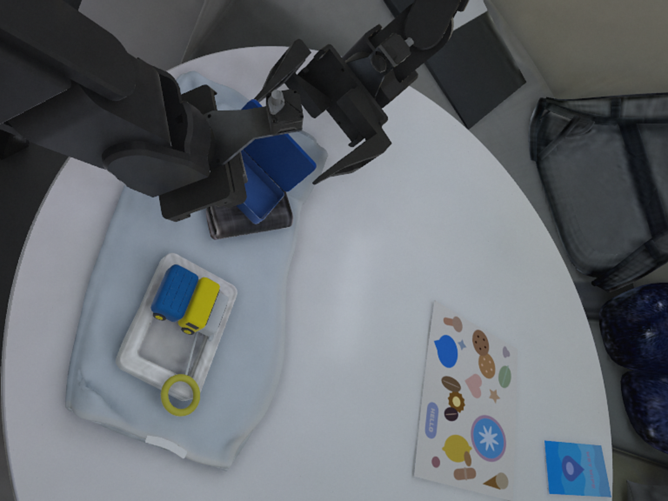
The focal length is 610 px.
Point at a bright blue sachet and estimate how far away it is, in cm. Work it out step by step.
Pixel: (580, 460)
Opposite edges: (576, 495), (579, 443)
Apparent size = √((579 - 576)² + (495 - 443)²) = 52 px
Physical size ≈ 6.7 cm
Depth = focal length × physical size / apparent size = 610 × 6.7 / 52 = 78.6 cm
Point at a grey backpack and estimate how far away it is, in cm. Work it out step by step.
Pixel: (637, 190)
Opposite edges: (628, 94), (635, 281)
Apparent size = √((635 - 628)² + (281 - 94)²) = 187 px
Physical size ≈ 41.6 cm
Depth = focal length × physical size / apparent size = 610 × 41.6 / 187 = 135.7 cm
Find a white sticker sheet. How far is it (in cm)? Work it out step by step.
Pixel: (475, 384)
Opposite edges: (463, 488), (479, 327)
Apparent size = √((479 - 463)² + (488 - 327)²) = 162 px
Physical size ≈ 19.8 cm
Depth = focal length × physical size / apparent size = 610 × 19.8 / 162 = 74.6 cm
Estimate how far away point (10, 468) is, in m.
0.464
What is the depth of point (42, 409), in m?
0.488
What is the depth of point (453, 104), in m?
1.278
